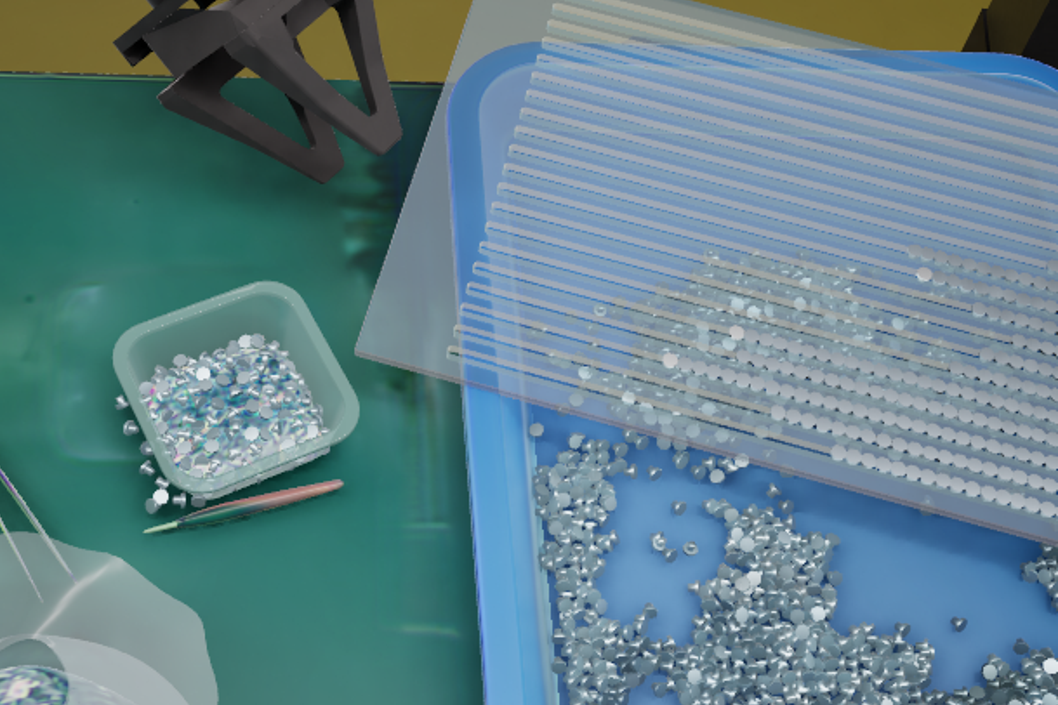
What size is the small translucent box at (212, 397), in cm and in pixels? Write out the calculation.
True size ≈ 8.2 cm
Edges: (142, 431), (328, 343)
Size in pixels = √((328 - 142)² + (431 - 343)²) = 206 px
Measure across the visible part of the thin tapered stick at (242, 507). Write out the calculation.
True size ≈ 8.1 cm
Edges: (144, 532), (343, 482)
Size in pixels = √((343 - 144)² + (532 - 482)²) = 205 px
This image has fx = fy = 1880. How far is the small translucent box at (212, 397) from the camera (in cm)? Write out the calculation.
Depth = focal length · true size / size in pixels = 1880 · 8.2 / 206 = 74.8 cm
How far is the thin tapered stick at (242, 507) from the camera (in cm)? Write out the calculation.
Depth = focal length · true size / size in pixels = 1880 · 8.1 / 205 = 74.3 cm
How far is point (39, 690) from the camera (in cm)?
67.4
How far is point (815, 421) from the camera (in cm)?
74.3
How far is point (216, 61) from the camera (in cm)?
78.9
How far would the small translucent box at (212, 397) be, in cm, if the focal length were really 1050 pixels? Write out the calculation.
Depth = focal length · true size / size in pixels = 1050 · 8.2 / 206 = 41.8 cm
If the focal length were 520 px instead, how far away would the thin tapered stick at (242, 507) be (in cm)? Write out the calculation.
Depth = focal length · true size / size in pixels = 520 · 8.1 / 205 = 20.5 cm
